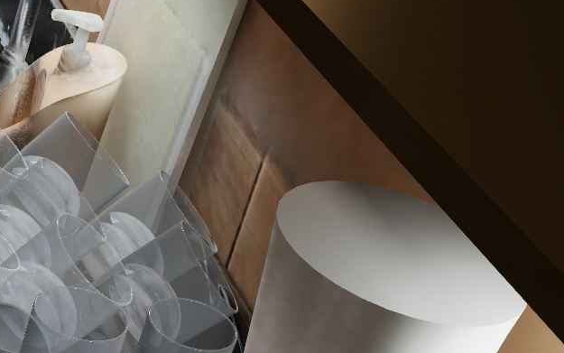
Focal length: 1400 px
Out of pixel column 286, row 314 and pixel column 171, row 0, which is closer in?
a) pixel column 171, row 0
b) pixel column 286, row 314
b) pixel column 286, row 314
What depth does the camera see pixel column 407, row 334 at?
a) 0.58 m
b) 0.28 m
a) 0.58 m
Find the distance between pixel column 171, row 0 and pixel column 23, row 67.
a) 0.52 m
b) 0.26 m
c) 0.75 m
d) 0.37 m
b) 0.26 m
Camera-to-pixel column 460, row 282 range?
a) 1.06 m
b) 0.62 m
b) 0.62 m
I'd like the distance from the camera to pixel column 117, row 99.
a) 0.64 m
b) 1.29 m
b) 1.29 m
